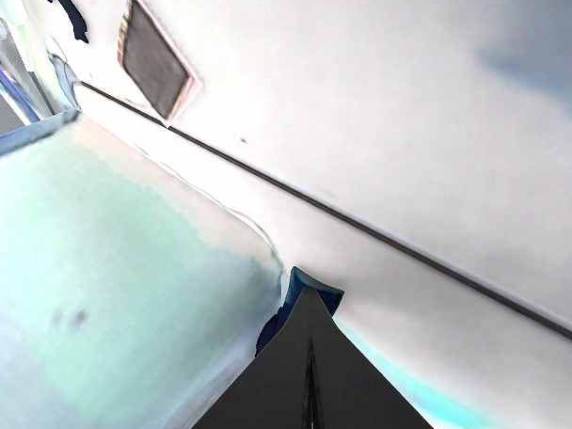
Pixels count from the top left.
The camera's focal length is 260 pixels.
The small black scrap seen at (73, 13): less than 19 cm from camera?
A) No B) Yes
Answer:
B
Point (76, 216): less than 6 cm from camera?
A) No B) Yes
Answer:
A
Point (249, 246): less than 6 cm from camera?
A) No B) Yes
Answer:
A
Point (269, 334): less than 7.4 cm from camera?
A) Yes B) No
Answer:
B
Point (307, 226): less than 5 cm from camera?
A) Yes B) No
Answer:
B
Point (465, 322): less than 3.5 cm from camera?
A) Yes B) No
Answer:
B
